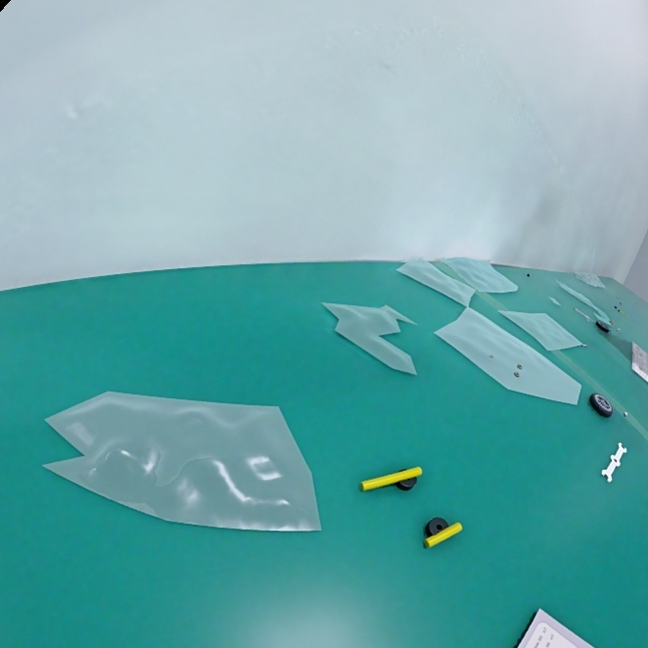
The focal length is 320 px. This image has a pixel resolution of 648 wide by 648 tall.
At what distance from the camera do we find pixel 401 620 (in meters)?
0.09

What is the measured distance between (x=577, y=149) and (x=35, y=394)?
1029 mm

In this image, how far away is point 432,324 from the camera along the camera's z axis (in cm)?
32.1

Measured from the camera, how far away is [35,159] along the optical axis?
0.17 m

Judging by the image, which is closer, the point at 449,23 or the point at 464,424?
the point at 464,424

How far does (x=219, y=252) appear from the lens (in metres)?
0.32

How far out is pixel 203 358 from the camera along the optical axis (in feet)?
0.68

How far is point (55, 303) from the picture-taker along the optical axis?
8.43 inches

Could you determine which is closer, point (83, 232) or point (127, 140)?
point (127, 140)

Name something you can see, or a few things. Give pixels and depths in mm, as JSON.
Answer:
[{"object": "white instruction sheet", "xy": [641, 358], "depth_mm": 419}, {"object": "clear wrapper", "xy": [371, 320], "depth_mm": 286}, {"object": "clear plastic bag", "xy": [239, 468], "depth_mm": 137}, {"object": "clear plastic sheet", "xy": [545, 374], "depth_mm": 285}]

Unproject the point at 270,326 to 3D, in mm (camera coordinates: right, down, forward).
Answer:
(-43, 2, 258)

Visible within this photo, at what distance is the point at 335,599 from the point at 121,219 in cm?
32.4

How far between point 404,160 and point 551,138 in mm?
429

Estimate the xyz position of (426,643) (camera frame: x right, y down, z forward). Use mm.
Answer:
(41, 135, 82)

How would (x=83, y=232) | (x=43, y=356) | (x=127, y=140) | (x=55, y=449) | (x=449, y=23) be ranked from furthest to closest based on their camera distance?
(x=449, y=23) > (x=83, y=232) > (x=127, y=140) > (x=43, y=356) > (x=55, y=449)

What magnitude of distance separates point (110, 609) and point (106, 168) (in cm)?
30.6

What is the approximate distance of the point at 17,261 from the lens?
0.673 feet

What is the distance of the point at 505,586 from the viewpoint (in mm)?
104
